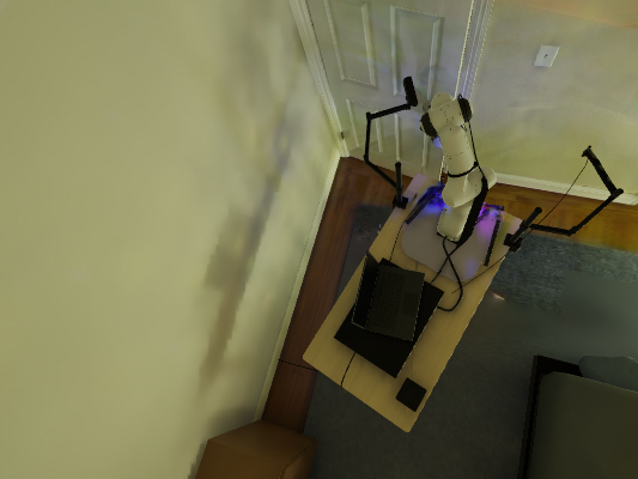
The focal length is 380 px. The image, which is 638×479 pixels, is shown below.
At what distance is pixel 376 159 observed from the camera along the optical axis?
312.8cm

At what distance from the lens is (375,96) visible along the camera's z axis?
234.4 centimetres

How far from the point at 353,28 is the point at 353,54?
18.5 cm

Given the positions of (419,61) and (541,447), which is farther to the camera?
(541,447)

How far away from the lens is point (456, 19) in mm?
1587

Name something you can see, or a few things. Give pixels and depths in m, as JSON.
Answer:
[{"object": "laptop", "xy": [403, 287], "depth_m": 1.888}]

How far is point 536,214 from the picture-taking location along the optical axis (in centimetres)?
155.3

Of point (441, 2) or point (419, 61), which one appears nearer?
point (441, 2)

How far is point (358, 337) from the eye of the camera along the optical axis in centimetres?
187.7

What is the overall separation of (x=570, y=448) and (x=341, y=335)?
1316 millimetres

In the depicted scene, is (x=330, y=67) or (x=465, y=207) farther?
(x=330, y=67)

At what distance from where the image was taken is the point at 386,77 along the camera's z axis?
83.98 inches

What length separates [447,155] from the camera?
1603 mm

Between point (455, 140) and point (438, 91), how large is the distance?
2.076 feet

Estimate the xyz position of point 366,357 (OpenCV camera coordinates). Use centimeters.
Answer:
(23.4, 57.1, 183.8)

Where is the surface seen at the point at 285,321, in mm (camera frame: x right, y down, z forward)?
(-247, 616, 2873)

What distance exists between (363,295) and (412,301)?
0.896ft

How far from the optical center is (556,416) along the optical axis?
77.71 inches
